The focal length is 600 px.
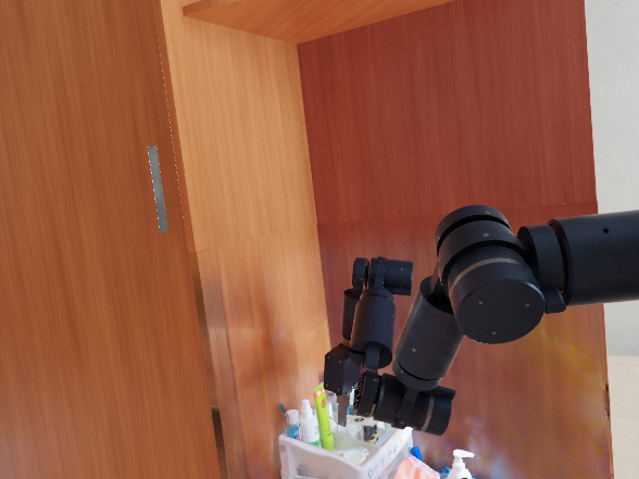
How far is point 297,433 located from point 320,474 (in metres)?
0.095

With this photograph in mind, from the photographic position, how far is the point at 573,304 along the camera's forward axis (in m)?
0.687

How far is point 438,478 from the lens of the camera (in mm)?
1305

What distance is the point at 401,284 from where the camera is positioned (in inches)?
43.55

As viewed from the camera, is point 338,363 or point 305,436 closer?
point 338,363

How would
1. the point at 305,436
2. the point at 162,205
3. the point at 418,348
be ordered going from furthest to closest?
the point at 305,436
the point at 162,205
the point at 418,348

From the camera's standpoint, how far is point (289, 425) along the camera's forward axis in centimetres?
125.4

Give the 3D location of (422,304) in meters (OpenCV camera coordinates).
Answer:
(0.135, 0.087, 0.800)

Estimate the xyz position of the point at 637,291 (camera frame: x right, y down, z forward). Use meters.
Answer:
(0.343, 0.057, 0.669)

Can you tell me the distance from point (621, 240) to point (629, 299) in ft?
0.239

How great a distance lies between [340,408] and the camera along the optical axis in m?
1.196

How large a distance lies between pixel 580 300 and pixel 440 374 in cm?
24.0

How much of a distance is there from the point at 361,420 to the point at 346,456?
0.342 feet

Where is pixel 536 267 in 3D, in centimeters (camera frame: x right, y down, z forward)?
(23.8, 3.2, 67.4)

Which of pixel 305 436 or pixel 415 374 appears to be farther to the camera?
pixel 305 436

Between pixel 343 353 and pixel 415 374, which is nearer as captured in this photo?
pixel 415 374

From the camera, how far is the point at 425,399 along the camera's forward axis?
35.63 inches

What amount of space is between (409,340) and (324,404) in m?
0.506

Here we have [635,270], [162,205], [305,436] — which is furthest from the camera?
[305,436]

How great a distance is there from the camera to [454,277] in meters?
0.675

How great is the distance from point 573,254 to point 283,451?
79.8cm

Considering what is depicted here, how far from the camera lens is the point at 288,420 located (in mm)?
1250

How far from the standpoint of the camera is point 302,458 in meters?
1.215
